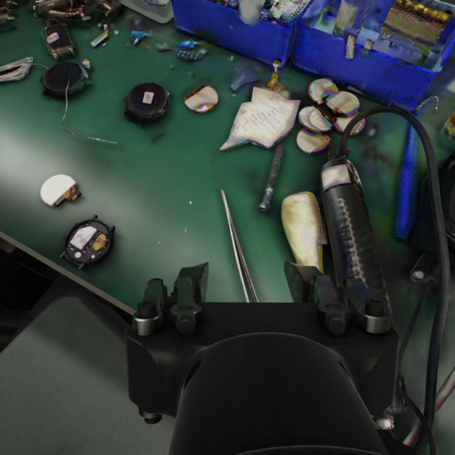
Seen from the gripper's frame, the fingertips reach the black round housing @ (x=150, y=109) by moving 9.3 centimetres left, 12.4 centimetres up and 14.5 centimetres forward.
Measured along the approach axis, the fingertips are short of the black electric screwdriver @ (x=343, y=200) by 5.8 centimetres.
The arm's lateral step to align the jaws with point (x=313, y=66) is 7.9 centimetres right.
The forward offset of the white paper sheet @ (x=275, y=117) from the gripper's fingertips along the gripper's pointing direction is 14.8 centimetres.
